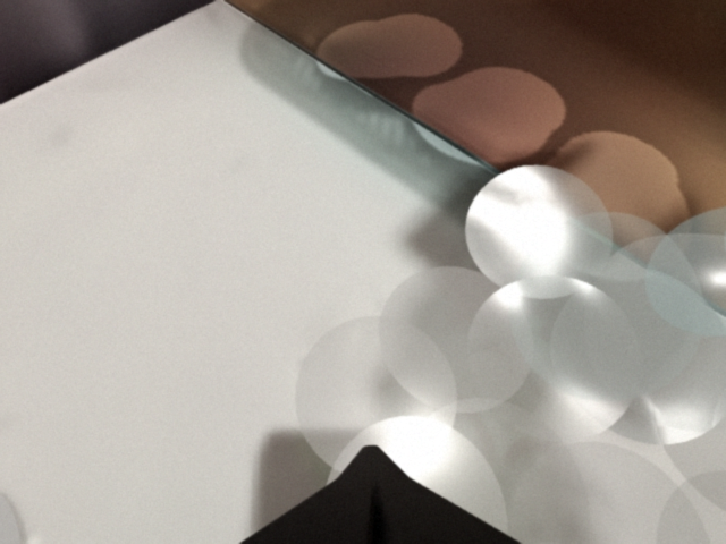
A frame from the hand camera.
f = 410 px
depth reading for the clear disc at column 610, row 510	13.0 cm.
Euclidean point column 371, row 473–the clear disc at column 610, row 510	9.6 cm.
farthest of point column 453, row 515 and point column 382, row 470	Point column 382, row 470.
